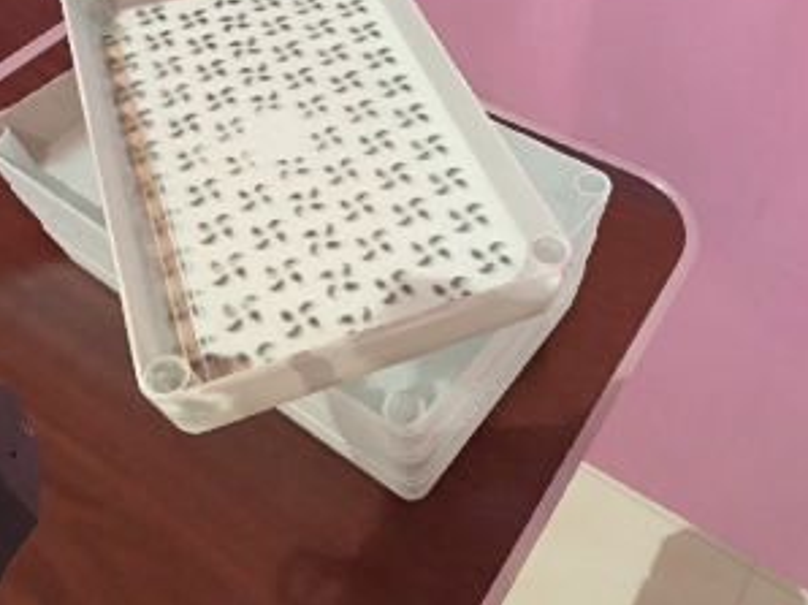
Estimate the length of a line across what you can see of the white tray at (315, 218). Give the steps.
Physical span ~ 19.1 cm
Edge pixels: (103, 203), (493, 123)
Span in the image = sqrt((493 - 103)**2 + (203 - 123)**2) = 398 px
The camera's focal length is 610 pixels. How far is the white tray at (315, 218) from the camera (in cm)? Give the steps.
Depth = focal length * physical span / span in the image = 610 * 19.1 / 398 = 29.3 cm
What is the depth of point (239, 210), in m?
0.31
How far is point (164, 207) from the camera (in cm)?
30.8
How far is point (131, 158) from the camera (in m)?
0.32
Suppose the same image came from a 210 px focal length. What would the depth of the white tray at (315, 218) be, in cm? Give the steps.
Depth = focal length * physical span / span in the image = 210 * 19.1 / 398 = 10.1 cm
